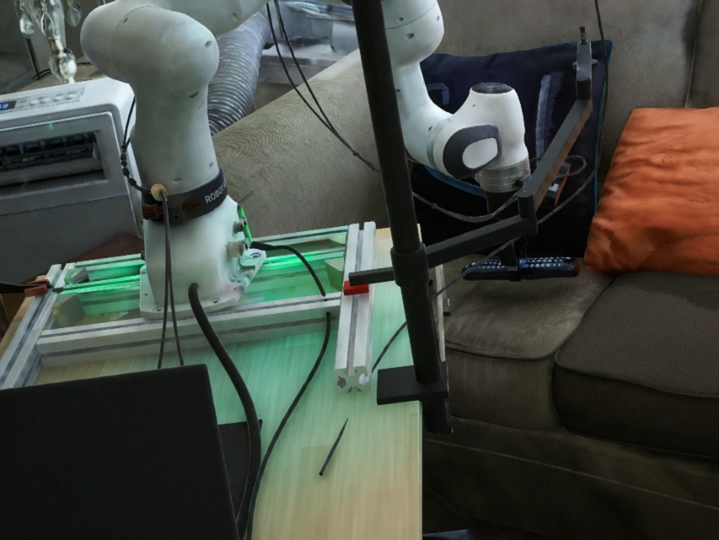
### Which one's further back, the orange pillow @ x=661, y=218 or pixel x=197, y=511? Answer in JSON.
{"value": "orange pillow @ x=661, y=218"}

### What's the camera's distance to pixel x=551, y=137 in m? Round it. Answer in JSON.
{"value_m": 2.4}

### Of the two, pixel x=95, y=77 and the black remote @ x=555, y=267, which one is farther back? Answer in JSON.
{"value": "pixel x=95, y=77"}

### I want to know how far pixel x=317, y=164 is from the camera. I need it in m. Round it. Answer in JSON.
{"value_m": 2.6}

